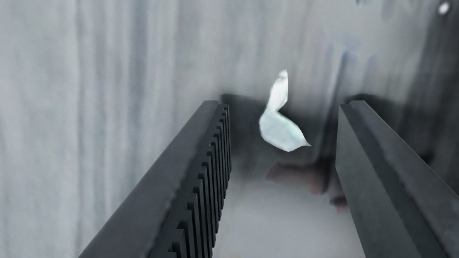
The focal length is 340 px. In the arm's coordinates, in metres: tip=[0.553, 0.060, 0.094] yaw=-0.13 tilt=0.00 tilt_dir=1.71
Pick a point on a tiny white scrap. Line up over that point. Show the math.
Tiny white scrap: at (287, 137)
Where the gripper would land: (283, 129)
Gap right in the picture ≈ 0.001 m
Gap up in the picture ≈ -0.003 m
Picture right, in the arm's axes = (cos(yaw), sin(yaw)) = (cos(-0.13), sin(-0.13)) = (0.992, -0.130)
Picture up, in the arm's axes = (-sin(yaw), cos(yaw)) = (0.130, 0.992)
Move = gap right × picture right + gap up × picture up = 0.001 × (0.992, -0.130) + (-0.003) × (0.130, 0.992) = (0.001, -0.003) m
New position = tip + move = (0.553, 0.060) + (0.001, -0.003) = (0.554, 0.057) m
Distance to move = √(0.001² + (-0.003)²) = 0.003 m
Already lined up (within 0.02 m)? 0.003 < 0.02, so yes
